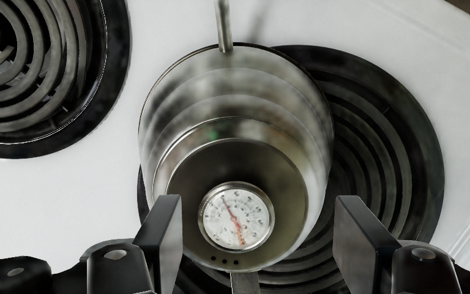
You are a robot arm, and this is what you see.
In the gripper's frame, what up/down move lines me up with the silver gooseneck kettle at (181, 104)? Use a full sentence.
The up/down move of the end effector in its own frame that lines it up with the silver gooseneck kettle at (181, 104) is 2.7cm up.
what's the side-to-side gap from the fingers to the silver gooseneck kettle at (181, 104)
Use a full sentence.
The lateral offset of the silver gooseneck kettle at (181, 104) from the gripper fingertips is 3.7cm left.
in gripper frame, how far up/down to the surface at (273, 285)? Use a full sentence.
The TCP, moving up or down in the tool frame to center on the surface at (273, 285), needs to go 15.4cm down.
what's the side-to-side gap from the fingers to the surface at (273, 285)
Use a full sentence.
The lateral offset of the surface at (273, 285) from the gripper fingertips is 2.8cm right.
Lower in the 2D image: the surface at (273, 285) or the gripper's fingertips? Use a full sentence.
The surface at (273, 285) is lower in the 2D image.
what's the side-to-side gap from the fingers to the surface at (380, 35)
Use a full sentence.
The lateral offset of the surface at (380, 35) from the gripper fingertips is 9.7cm right.
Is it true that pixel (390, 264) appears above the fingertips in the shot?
No.
